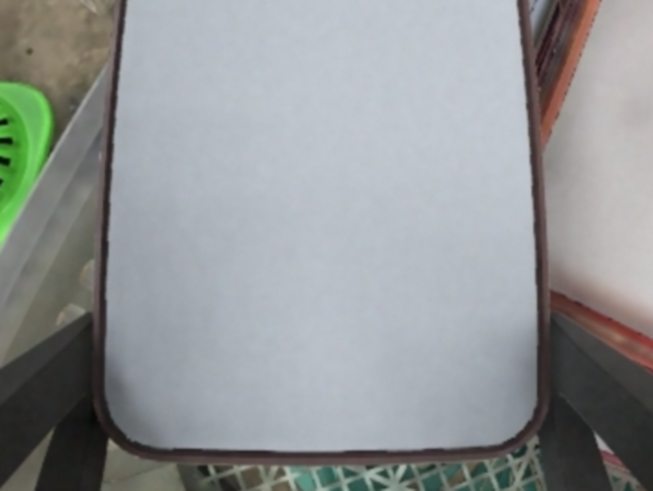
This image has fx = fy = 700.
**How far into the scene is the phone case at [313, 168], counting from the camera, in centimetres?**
11.0 centimeters.

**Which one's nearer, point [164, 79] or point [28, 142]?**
Point [164, 79].

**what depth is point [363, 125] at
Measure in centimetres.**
11.1 centimeters.

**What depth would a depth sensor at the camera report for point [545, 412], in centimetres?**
10.6 centimeters.

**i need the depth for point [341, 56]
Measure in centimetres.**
11.3 centimeters.

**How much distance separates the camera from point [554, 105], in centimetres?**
16.1 centimeters.

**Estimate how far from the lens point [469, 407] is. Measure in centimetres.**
10.6 centimeters.

